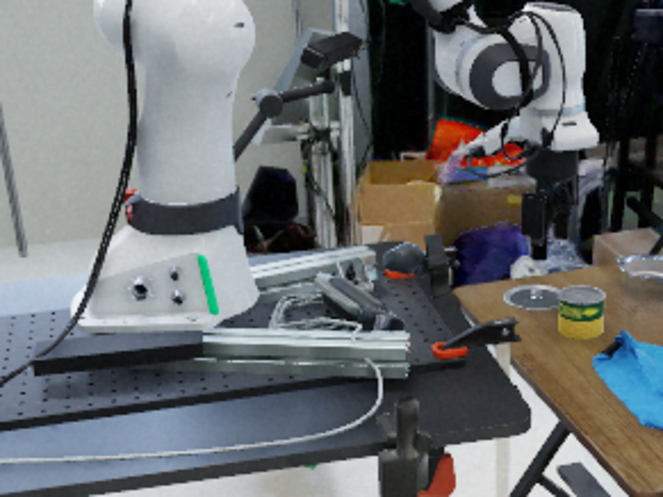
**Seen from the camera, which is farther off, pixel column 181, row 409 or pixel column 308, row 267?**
pixel column 308, row 267

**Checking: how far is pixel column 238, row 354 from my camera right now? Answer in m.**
approx. 1.27 m

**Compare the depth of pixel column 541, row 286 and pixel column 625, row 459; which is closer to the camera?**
pixel column 625, row 459

